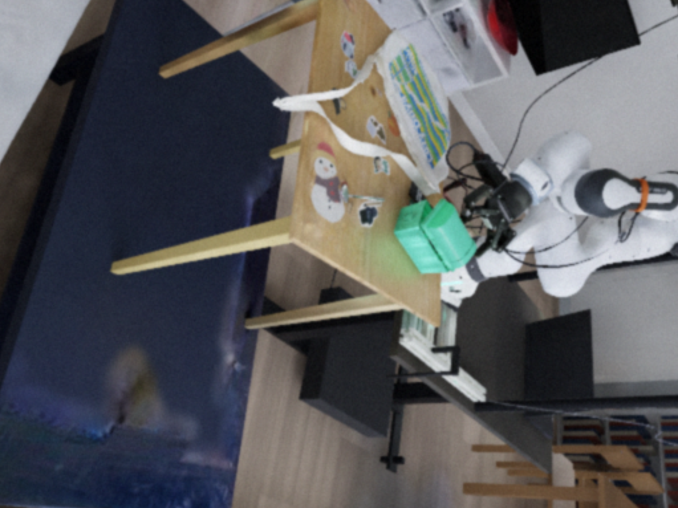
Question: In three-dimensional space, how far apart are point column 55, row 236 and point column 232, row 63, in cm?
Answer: 75 centimeters

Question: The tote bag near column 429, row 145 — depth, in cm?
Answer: 144 centimeters

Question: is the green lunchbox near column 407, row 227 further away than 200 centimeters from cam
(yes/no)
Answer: No

